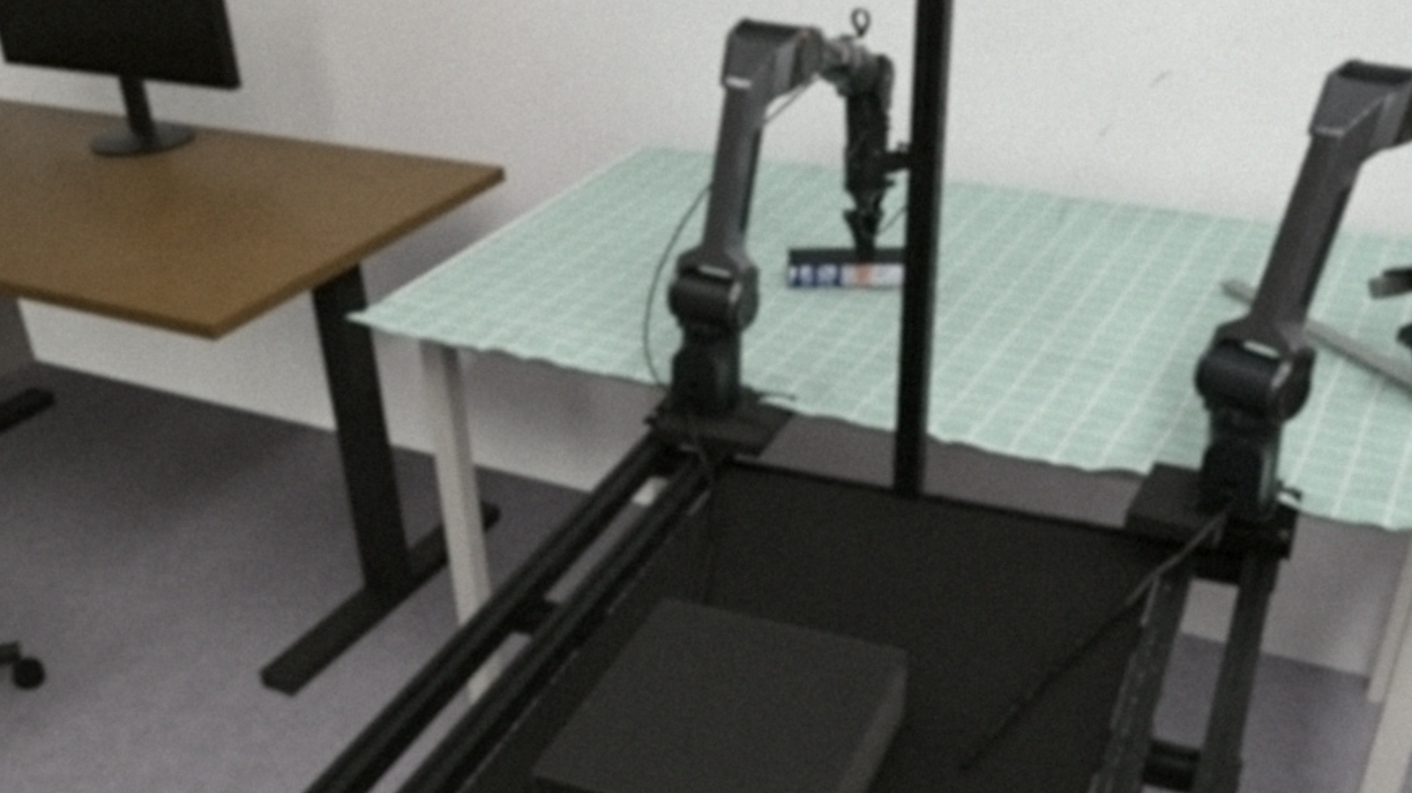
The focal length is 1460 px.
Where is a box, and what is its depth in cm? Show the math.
Position in the image: (693, 753)
Endpoints: (584, 702), (868, 787)
Apparent size = sqrt((868 - 584)^2 + (787 - 702)^2) = 296 px
Actual size ≈ 24.3 cm
Distance = focal length * actual size / apparent size = 1460 * 24.3 / 296 = 119.9 cm
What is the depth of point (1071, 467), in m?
1.711
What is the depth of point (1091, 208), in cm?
224.1
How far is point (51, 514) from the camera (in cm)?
310.4
